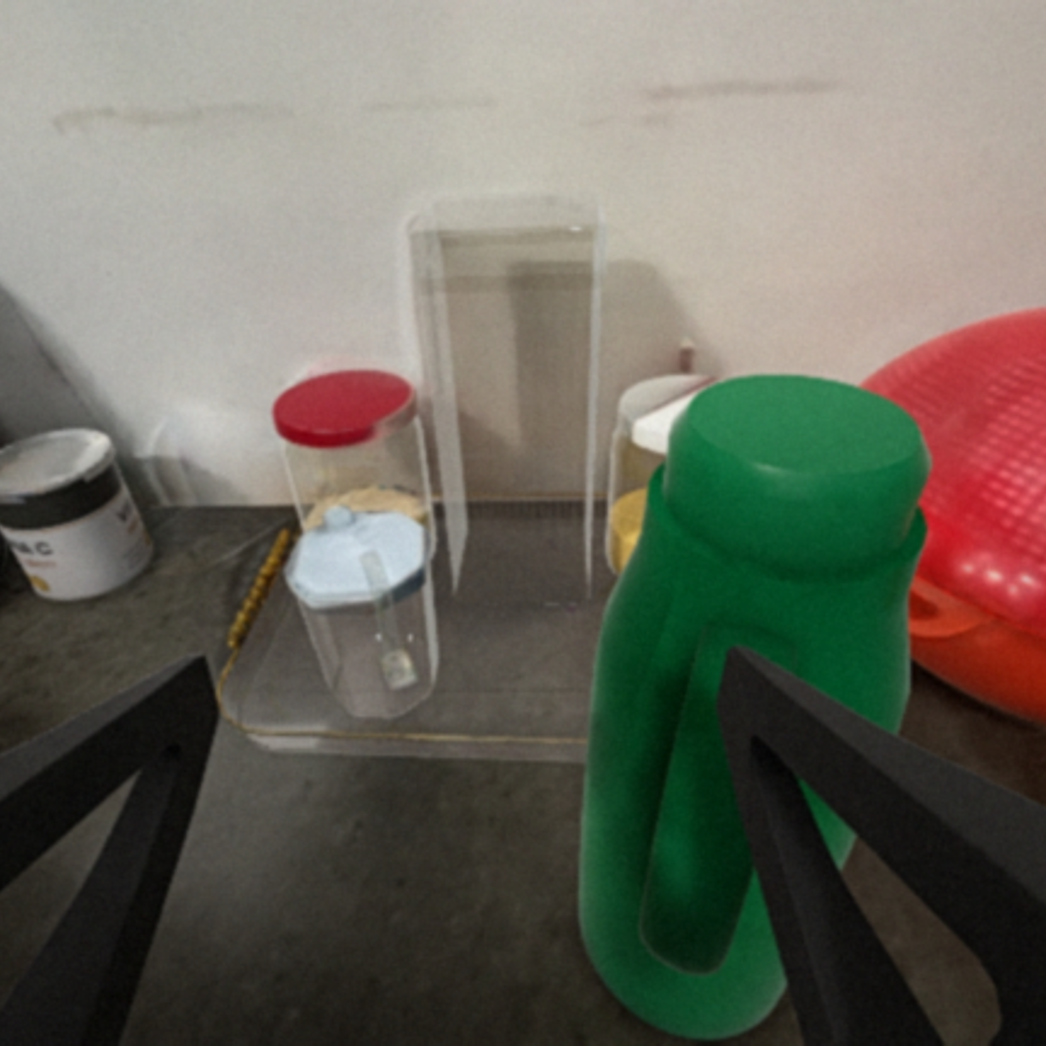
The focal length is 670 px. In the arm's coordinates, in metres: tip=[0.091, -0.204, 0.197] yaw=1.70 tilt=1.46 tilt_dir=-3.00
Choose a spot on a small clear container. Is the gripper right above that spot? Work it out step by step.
Small clear container: at (378, 676)
Going straight down, the gripper lands: below the picture
Error right in the picture: about -0.073 m
Error up in the picture: about 0.185 m
Picture right, in the arm's axes = (cos(yaw), sin(yaw)) = (cos(1.70), sin(1.70)) = (-0.129, 0.992)
Picture up, in the arm's axes = (-sin(yaw), cos(yaw)) = (-0.992, -0.129)
Move = error right * picture right + error up * picture up = -0.073 * (-0.129, 0.992) + 0.185 * (-0.992, -0.129) = (-0.174, -0.096) m
Goal = tip + move = (0.091, -0.204) + (-0.174, -0.096) = (-0.083, -0.300) m
Length of the move = sqrt((-0.174)^2 + (-0.096)^2) = 0.199 m
Lined up (within 0.02 m)? 0.199 >= 0.02, so no
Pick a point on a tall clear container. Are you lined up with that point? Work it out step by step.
Tall clear container: at (514, 439)
Going straight down, the gripper lands: below the picture
Error right in the picture: about 0.012 m
Error up in the picture: about 0.286 m
Picture right, in the arm's axes = (cos(yaw), sin(yaw)) = (cos(1.70), sin(1.70)) = (-0.129, 0.992)
Picture up, in the arm's axes = (-sin(yaw), cos(yaw)) = (-0.992, -0.129)
Move = error right * picture right + error up * picture up = 0.012 * (-0.129, 0.992) + 0.286 * (-0.992, -0.129) = (-0.285, -0.025) m
Goal = tip + move = (0.091, -0.204) + (-0.285, -0.025) = (-0.194, -0.229) m
Length of the move = sqrt((-0.285)^2 + (-0.025)^2) = 0.286 m
Lined up (within 0.02 m)? 0.286 >= 0.02, so no
